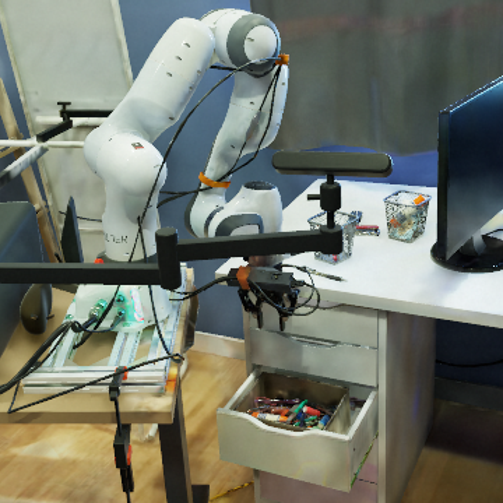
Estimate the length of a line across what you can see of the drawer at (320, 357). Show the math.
Actual span ≈ 32.6 cm
Edges: (250, 346), (378, 367)
Apparent span = √((378 − 250)² + (367 − 346)²) = 130 px
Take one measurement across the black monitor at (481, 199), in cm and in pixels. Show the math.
Actual span ≈ 44.0 cm
Edges: (477, 273), (490, 82)
Apparent span = √((490 − 477)² + (273 − 82)²) = 191 px
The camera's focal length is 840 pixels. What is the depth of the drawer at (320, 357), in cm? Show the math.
Depth = focal length × actual span ÷ apparent span = 840 × 32.6 ÷ 130 = 210.6 cm
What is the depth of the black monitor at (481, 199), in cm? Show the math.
Depth = focal length × actual span ÷ apparent span = 840 × 44.0 ÷ 191 = 193.5 cm
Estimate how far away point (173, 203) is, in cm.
301.7
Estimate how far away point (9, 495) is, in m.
2.54
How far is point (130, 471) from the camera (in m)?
1.53
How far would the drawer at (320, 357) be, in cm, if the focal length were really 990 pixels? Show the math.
Depth = focal length × actual span ÷ apparent span = 990 × 32.6 ÷ 130 = 248.3 cm
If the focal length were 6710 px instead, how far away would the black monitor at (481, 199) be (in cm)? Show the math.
Depth = focal length × actual span ÷ apparent span = 6710 × 44.0 ÷ 191 = 1545.8 cm
